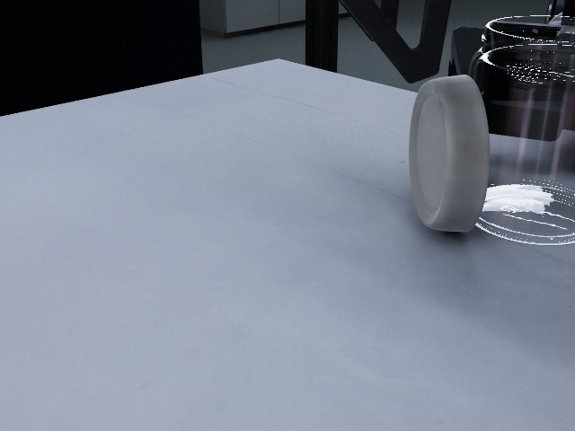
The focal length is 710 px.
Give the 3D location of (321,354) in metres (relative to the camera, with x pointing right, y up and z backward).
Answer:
(0.014, -0.057, -0.291)

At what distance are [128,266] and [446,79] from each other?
188mm

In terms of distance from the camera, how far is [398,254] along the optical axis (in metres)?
0.369

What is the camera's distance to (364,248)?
0.375m

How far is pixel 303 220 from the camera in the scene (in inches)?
15.99

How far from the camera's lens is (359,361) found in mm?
287

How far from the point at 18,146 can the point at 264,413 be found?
34.8 cm

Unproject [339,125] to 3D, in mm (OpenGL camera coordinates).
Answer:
(41, 71, -563)

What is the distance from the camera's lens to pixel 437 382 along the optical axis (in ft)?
0.901

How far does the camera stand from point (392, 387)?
27.2 cm

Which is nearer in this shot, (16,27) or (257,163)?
(257,163)

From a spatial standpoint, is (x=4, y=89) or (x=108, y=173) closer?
(x=108, y=173)

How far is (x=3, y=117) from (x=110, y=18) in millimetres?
1577

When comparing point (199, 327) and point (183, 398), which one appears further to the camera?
point (199, 327)

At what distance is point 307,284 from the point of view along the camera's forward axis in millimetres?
342

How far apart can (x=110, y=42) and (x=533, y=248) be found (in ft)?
6.257

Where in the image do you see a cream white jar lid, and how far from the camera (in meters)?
(451,154), 0.344 meters

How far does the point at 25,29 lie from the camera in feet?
6.092
